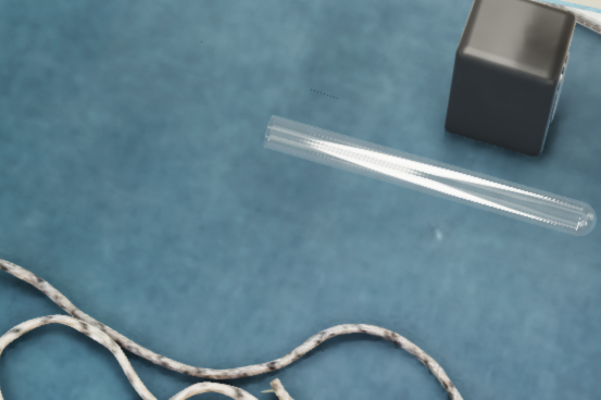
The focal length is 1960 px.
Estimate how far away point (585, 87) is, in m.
1.19
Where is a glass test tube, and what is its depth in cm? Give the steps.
Pixel: (304, 141)
Edge pixels: (266, 130), (595, 223)
Size in pixels = √((595 − 266)² + (223 − 130)²) = 342 px
True size ≈ 19.2 cm
Distance from the camera = focal length × true size ÷ size in pixels = 1960 × 19.2 ÷ 342 = 110.0 cm
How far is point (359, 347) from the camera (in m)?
1.04
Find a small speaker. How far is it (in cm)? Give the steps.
Pixel: (512, 100)
Edge pixels: (455, 56), (561, 86)
Size in pixels = √((561 − 455)² + (86 − 56)²) = 110 px
True size ≈ 6.4 cm
Distance from the camera = focal length × true size ÷ size in pixels = 1960 × 6.4 ÷ 110 = 114.0 cm
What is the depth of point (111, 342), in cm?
102.3
